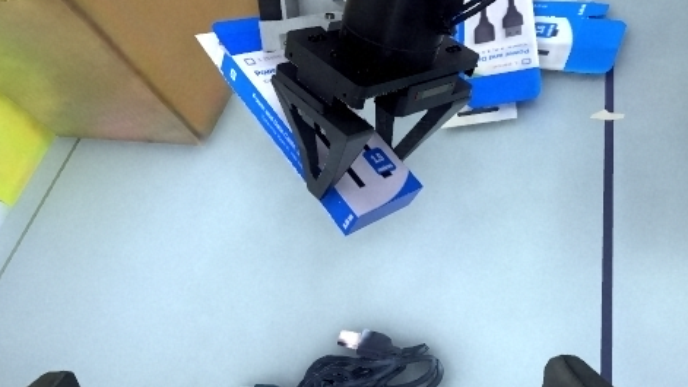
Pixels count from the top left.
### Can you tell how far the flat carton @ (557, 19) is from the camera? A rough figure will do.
48 centimeters

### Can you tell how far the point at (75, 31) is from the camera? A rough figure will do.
45 centimeters

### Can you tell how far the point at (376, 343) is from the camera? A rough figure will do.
37 centimeters

